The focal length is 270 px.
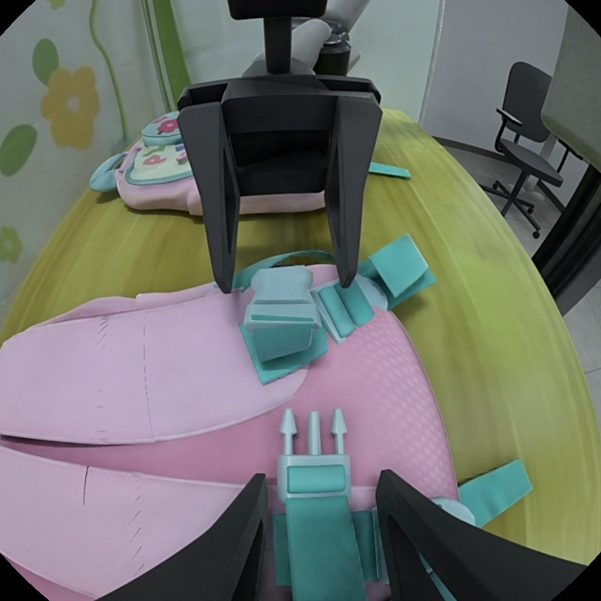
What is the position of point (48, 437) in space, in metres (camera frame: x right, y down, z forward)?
(-0.119, 0.066, 0.077)

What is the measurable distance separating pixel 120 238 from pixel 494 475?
35.2 centimetres

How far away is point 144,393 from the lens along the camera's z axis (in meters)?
0.09

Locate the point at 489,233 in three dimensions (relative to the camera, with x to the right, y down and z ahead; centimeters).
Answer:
(20.7, -7.2, 24.2)

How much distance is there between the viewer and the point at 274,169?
138 millimetres

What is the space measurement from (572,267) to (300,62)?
466 mm

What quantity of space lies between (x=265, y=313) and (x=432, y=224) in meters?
0.22

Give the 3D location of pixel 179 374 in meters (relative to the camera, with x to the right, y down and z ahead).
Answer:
(-0.049, 0.030, 0.101)

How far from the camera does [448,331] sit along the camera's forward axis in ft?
0.57

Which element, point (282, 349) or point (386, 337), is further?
point (386, 337)

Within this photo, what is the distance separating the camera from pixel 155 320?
11.2 cm

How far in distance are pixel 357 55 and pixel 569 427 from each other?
0.36 m

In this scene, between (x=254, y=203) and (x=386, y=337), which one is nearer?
(x=386, y=337)

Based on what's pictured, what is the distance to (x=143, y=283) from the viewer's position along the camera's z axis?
198mm

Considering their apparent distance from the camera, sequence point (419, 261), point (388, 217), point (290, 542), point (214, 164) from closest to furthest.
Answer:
point (290, 542), point (214, 164), point (419, 261), point (388, 217)

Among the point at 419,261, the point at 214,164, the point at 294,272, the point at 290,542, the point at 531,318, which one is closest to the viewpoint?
the point at 290,542

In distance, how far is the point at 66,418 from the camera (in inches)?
3.28

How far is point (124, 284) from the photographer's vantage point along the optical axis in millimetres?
198

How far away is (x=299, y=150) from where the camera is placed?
5.82 inches

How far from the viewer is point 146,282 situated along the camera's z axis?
0.654 feet

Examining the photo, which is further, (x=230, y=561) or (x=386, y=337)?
(x=386, y=337)

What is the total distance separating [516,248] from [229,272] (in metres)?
0.30

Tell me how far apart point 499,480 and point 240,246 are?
0.24m
